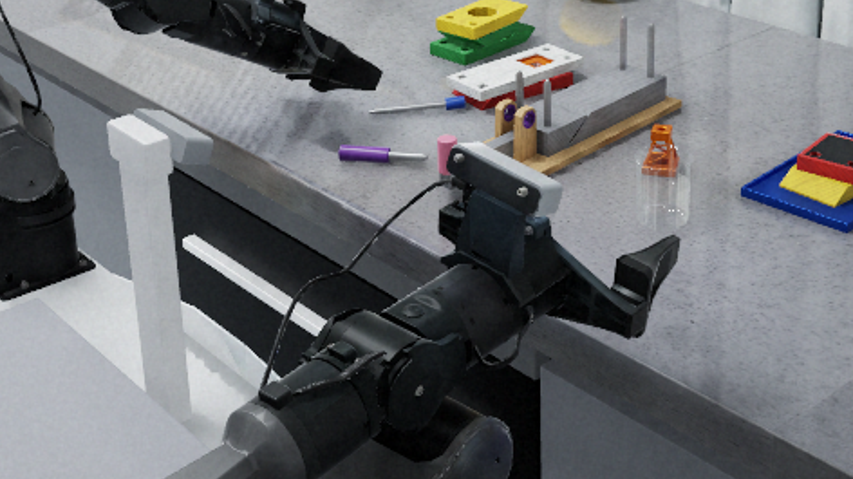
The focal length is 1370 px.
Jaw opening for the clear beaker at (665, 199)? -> 4 cm.
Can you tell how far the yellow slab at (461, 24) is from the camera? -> 151 cm.
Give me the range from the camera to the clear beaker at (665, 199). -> 112 cm.
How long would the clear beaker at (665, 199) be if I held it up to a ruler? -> 7 cm.
